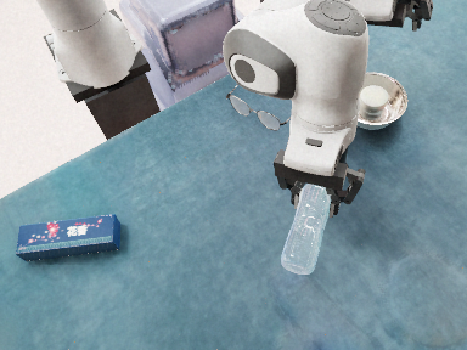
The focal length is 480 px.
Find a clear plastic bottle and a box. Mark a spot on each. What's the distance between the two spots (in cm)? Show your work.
Clear plastic bottle: at (315, 207), depth ≈ 74.4 cm
Box: at (76, 243), depth ≈ 80.3 cm
Difference across the image ≈ 40.1 cm
Depth difference = 80.3 - 74.4 = 5.9 cm
Total distance = √(difference across the image² + depth difference²) = √(40.1² + 5.9²) = 40.5 cm
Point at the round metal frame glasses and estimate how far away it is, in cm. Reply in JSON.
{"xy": [275, 120], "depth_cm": 92.3}
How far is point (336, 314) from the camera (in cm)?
77.1
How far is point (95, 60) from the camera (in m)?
0.957
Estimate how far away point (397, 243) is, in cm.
83.0
